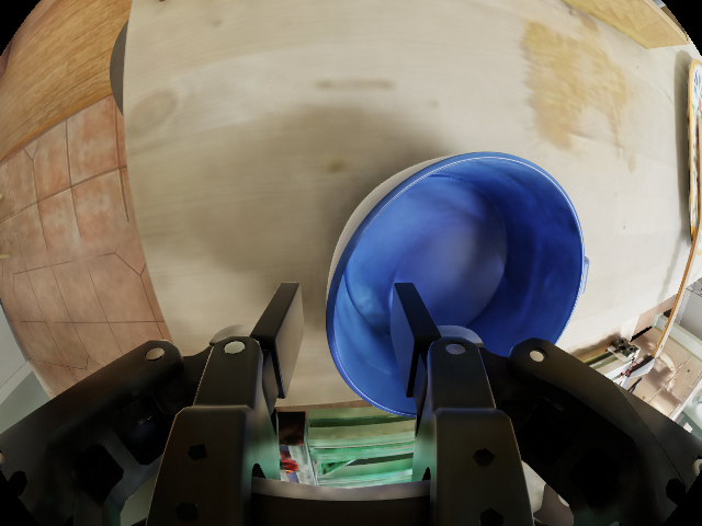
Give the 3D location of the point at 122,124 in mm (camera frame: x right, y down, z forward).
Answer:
(-958, -581, 797)

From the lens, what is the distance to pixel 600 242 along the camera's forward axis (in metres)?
0.14

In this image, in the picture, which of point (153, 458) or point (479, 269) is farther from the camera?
point (479, 269)

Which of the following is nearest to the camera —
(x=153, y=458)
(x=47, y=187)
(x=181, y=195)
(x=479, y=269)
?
(x=153, y=458)

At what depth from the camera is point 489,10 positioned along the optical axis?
0.297 feet

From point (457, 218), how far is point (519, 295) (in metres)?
0.05

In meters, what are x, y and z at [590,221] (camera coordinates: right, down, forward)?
(0.160, -0.027, 0.138)

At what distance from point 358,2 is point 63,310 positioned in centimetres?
200.5

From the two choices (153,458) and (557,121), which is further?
(557,121)

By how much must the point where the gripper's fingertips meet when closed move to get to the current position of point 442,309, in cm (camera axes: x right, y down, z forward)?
(5.0, 0.8, 3.8)

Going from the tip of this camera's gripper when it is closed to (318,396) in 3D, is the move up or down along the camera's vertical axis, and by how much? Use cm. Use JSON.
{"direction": "down", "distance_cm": 6.5}

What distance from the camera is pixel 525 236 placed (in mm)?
119

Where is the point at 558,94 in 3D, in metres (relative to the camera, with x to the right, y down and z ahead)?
(0.119, -0.096, 0.109)

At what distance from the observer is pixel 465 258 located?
13.3 centimetres

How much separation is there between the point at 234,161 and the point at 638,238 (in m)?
0.30

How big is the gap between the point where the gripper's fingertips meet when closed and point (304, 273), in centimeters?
3.6

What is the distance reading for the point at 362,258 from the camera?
0.416ft

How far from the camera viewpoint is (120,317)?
1.08 metres

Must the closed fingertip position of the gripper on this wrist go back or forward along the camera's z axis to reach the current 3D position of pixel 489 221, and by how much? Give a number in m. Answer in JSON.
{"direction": "forward", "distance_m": 0.024}

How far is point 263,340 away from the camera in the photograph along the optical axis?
0.210ft

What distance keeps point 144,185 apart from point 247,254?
0.06 m

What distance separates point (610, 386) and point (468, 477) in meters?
0.04

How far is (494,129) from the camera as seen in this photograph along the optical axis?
0.375 ft

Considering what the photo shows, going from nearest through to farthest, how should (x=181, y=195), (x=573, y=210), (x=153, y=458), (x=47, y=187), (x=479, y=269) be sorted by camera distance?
(x=153, y=458)
(x=573, y=210)
(x=181, y=195)
(x=479, y=269)
(x=47, y=187)

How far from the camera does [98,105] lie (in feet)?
2.42

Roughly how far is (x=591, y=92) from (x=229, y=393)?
0.751 ft

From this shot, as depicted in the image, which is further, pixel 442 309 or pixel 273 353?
pixel 442 309
